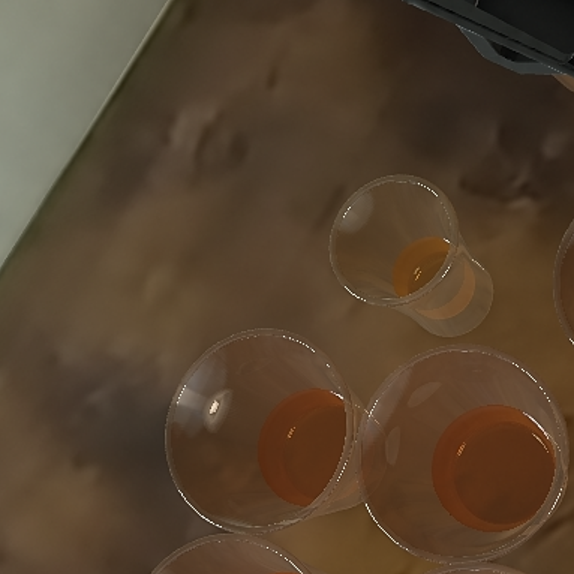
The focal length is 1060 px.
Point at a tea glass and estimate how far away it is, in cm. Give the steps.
Pixel: (438, 472)
Edge pixels: (355, 454), (569, 454)
Apparent span = 569 − 355 = 214 px
Actual span ≈ 6.8 cm
Distance = focal length × actual span ÷ apparent span = 1060 × 6.8 ÷ 214 = 33.7 cm
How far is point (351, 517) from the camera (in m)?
0.41
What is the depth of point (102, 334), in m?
0.46
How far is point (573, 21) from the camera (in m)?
0.25
